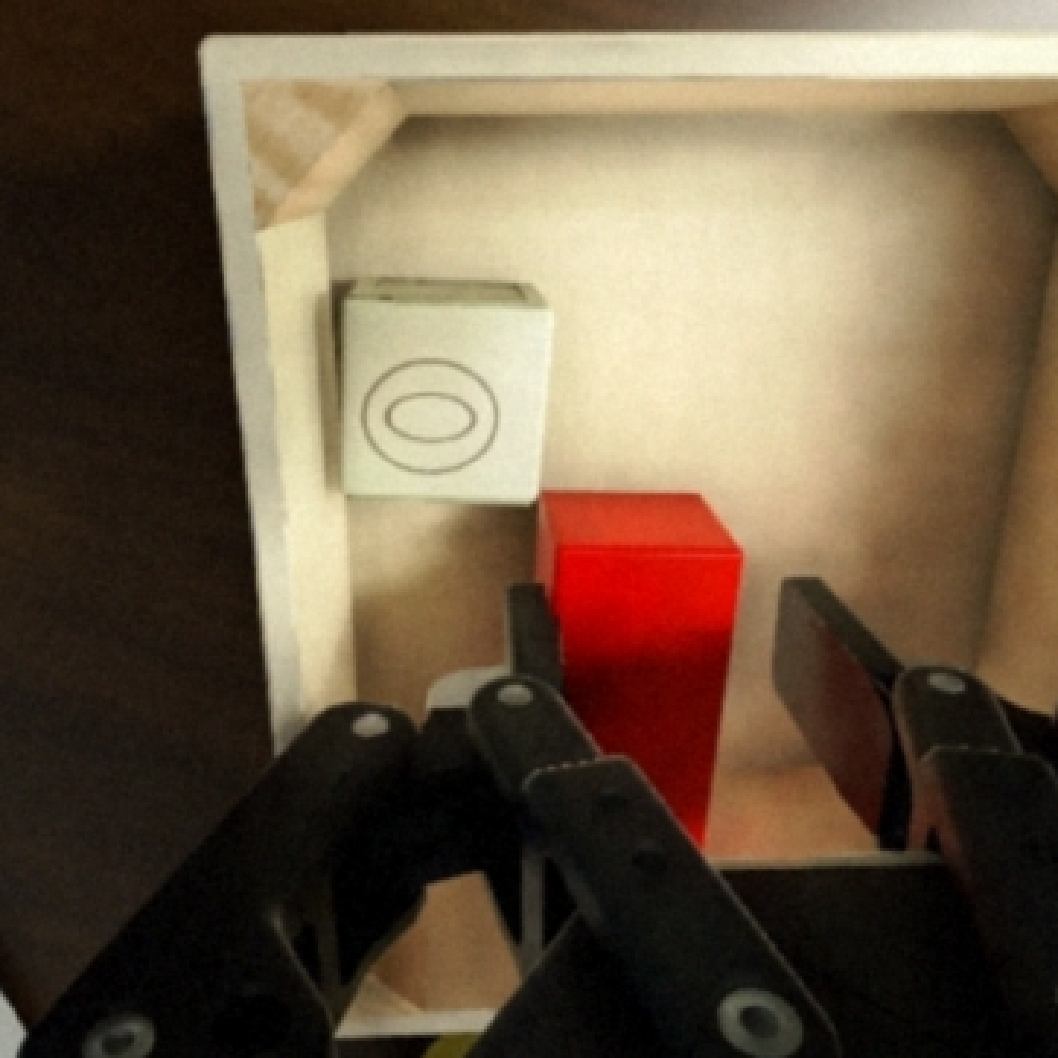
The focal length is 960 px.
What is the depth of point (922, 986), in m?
0.081
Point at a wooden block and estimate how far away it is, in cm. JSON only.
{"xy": [485, 383], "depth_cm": 13.7}
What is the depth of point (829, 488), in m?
0.176
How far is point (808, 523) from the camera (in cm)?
17.8
